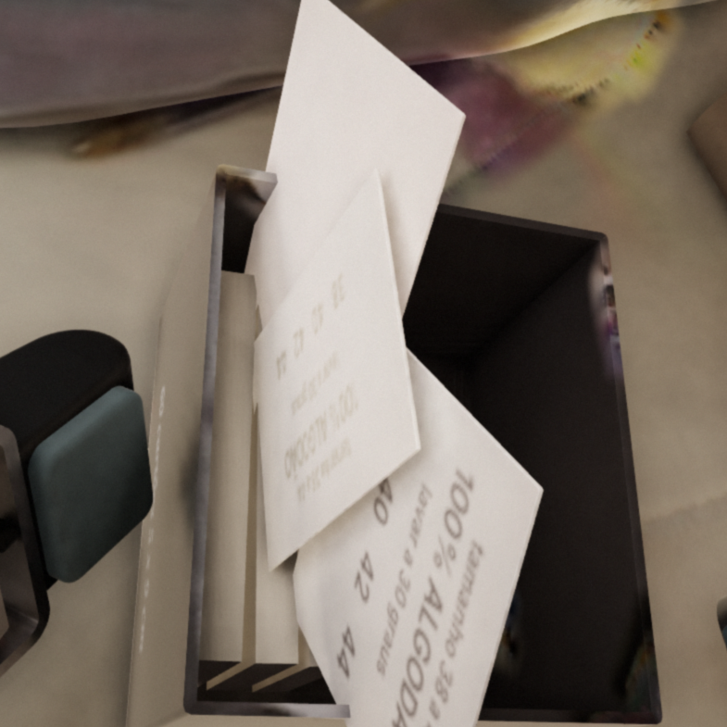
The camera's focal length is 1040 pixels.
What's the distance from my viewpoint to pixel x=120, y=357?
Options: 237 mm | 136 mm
136 mm
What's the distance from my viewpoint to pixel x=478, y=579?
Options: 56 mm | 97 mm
97 mm
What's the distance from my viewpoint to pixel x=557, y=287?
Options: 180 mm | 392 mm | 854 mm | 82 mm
180 mm
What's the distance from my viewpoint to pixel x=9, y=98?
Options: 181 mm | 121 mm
181 mm
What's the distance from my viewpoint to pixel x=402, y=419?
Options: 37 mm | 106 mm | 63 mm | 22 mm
106 mm
